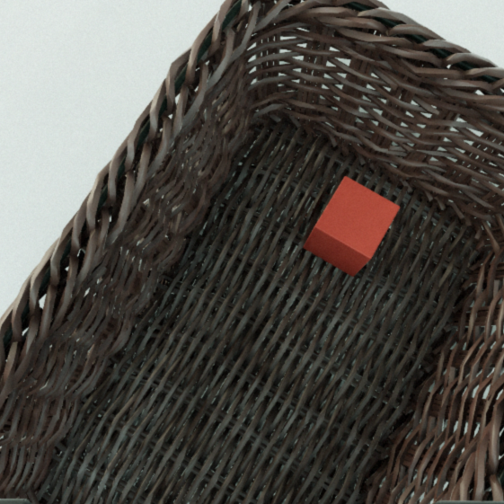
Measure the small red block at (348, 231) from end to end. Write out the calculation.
Physical size ~ 3.9 cm
Edge pixels: (330, 263), (372, 191)
Size in the image = sqrt((372 - 330)**2 + (263 - 191)**2) = 83 px
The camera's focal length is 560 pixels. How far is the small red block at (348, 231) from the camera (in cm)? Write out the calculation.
Depth = focal length * physical size / size in the image = 560 * 3.9 / 83 = 26.3 cm
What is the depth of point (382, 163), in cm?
28.6
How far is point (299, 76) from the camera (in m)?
0.268
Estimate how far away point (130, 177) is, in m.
0.219
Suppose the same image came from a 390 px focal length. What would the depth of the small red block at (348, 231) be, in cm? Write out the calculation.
Depth = focal length * physical size / size in the image = 390 * 3.9 / 83 = 18.3 cm
